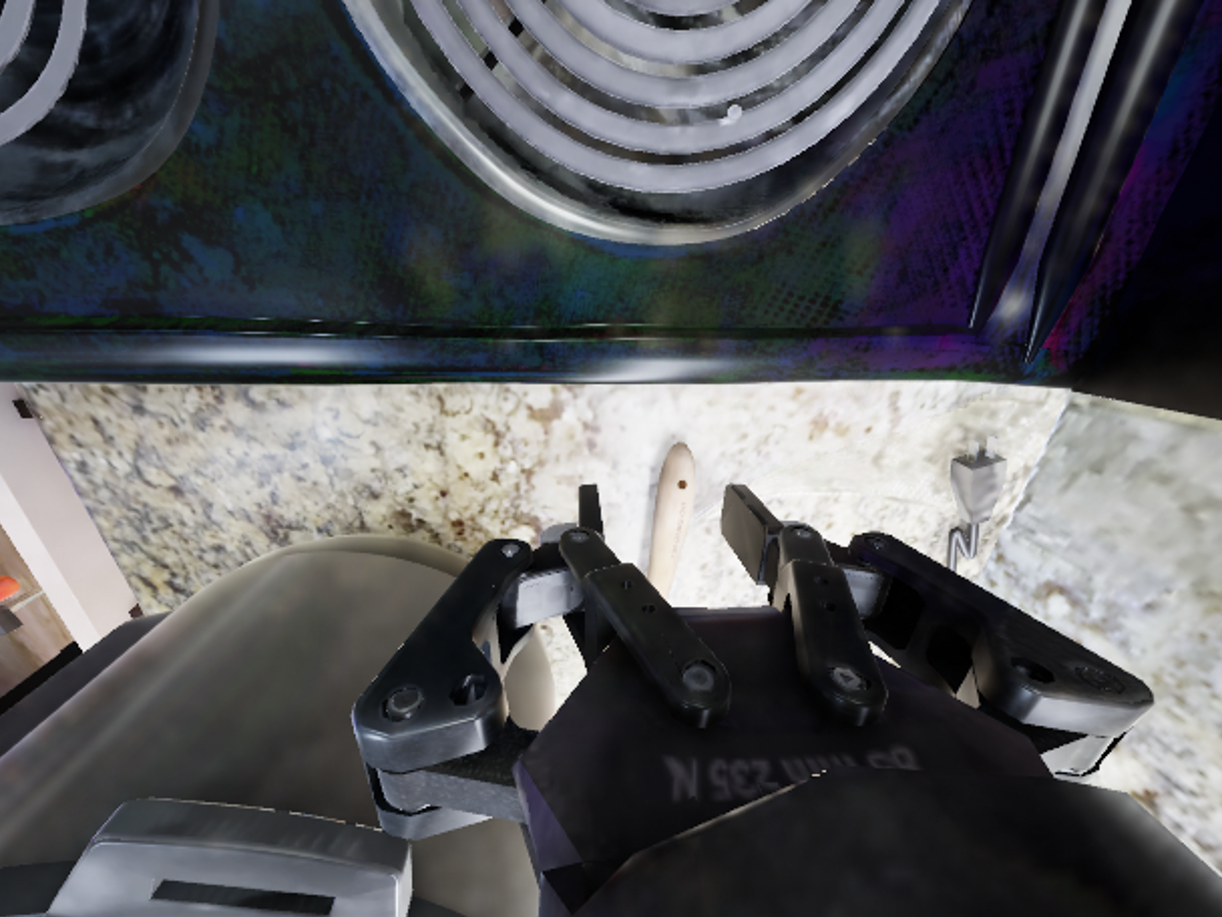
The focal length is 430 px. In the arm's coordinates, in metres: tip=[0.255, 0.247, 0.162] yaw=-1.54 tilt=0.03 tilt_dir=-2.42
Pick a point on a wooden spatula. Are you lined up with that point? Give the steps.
Wooden spatula: pixel (676, 521)
Where the gripper would land: (626, 427)
Error right in the image: about 0.029 m
Error up in the image: about -0.052 m
Image right, in the arm's axes = (cos(yaw), sin(yaw)) = (cos(-1.54), sin(-1.54)) = (0.031, -1.000)
Image up, in the arm's axes = (-sin(yaw), cos(yaw)) = (1.000, 0.031)
Move = error right * image right + error up * image up = 0.029 * (0.031, -1.000) + (-0.052) * (1.000, 0.031) = (-0.051, -0.031) m
Goal = tip + move = (0.255, 0.247) + (-0.051, -0.031) = (0.204, 0.216) m
Length of the move = sqrt((-0.051)^2 + (-0.031)^2) = 0.060 m
Lined up (within 0.02 m)? 0.060 >= 0.02, so no
